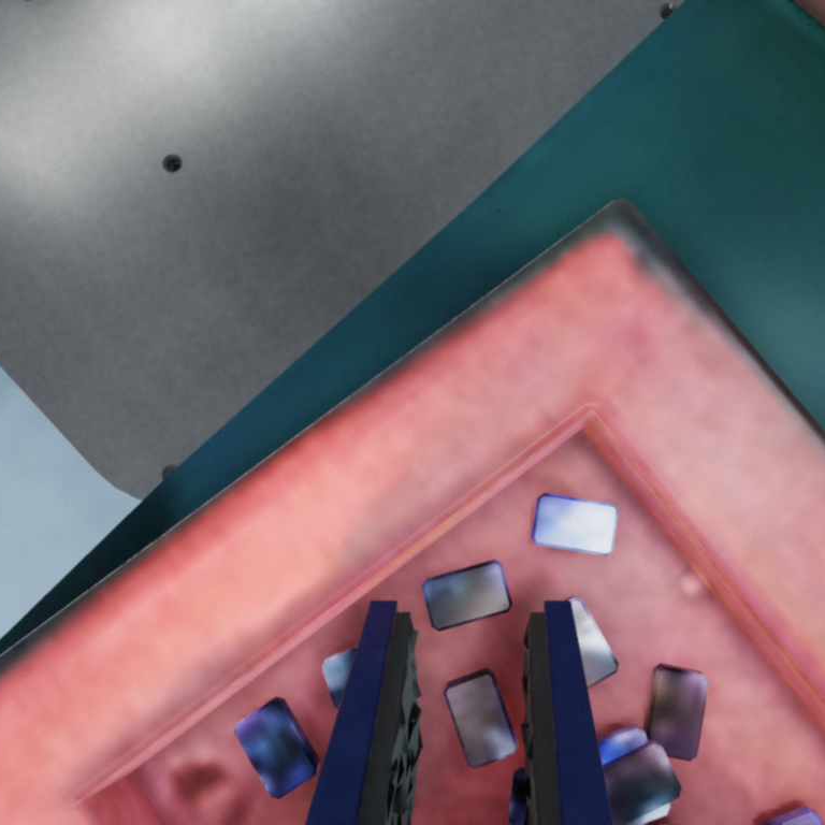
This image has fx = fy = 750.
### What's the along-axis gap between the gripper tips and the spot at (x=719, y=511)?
1.2cm

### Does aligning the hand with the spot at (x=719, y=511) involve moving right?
Yes

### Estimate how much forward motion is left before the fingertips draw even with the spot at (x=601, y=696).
0.7cm

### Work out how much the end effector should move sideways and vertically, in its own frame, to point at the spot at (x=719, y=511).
3.7cm to the right and 2.0cm up

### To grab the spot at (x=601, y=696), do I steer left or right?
Right

